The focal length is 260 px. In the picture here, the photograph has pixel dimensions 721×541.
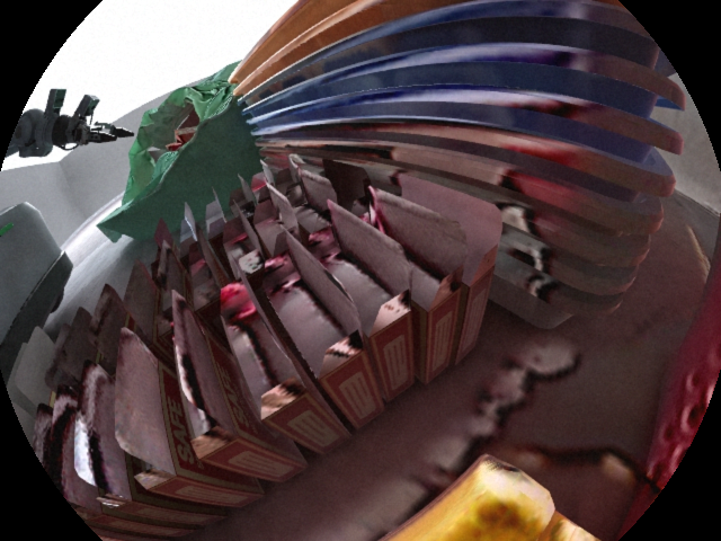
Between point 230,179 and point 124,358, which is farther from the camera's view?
point 230,179

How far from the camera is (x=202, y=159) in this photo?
0.289 metres

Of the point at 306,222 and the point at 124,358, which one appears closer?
the point at 124,358

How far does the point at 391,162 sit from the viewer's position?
0.148 meters

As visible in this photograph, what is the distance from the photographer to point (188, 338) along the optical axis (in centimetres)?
7.4

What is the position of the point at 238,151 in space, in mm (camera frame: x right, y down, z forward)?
(-176, -171, 315)

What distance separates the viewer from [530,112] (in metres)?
0.066

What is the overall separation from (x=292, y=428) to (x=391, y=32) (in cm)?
15.8

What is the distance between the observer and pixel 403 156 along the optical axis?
0.389 ft

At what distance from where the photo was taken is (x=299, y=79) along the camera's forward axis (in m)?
0.156

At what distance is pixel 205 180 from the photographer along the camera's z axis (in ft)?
1.058

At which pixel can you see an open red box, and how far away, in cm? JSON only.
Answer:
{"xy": [201, 384], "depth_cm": 6.1}

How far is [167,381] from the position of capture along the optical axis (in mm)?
88

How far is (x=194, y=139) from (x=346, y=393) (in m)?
0.343

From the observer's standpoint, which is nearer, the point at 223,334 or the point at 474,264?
the point at 474,264

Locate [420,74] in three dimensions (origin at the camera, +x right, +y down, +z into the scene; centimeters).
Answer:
(2.7, -8.7, 8.9)

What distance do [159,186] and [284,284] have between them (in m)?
0.327

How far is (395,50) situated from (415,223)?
85 millimetres

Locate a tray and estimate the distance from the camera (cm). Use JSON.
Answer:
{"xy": [430, 160], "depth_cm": 10.7}
